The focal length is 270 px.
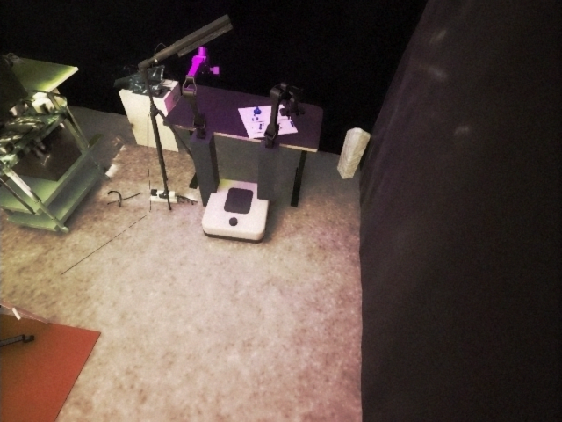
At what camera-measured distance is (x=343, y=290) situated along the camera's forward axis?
2.161 meters

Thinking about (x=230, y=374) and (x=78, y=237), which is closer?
(x=230, y=374)

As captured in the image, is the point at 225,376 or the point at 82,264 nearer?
the point at 225,376

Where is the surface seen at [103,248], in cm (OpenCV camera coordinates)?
(-143.6, 30.1, 218.1)

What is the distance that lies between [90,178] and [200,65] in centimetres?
153.9

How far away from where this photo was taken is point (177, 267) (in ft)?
7.032

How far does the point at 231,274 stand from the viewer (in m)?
2.151

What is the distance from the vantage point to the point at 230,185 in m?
2.432

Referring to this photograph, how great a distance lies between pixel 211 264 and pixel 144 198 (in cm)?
95.5

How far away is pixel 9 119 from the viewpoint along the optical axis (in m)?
1.852

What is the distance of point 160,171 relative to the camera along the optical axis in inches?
107.61

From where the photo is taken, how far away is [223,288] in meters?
2.077

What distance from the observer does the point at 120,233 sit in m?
2.272

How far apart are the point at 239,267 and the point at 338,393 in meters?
1.104

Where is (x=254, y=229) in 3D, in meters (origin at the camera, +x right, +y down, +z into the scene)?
(-0.215, 0.152, 2.170)

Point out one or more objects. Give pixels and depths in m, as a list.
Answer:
- light stand [212, 27]: 1.566 m
- cart [36, 198]: 1.896 m
- tall pale block [354, 153]: 2.636 m

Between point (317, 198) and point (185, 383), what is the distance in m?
1.859

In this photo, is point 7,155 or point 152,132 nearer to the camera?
point 7,155
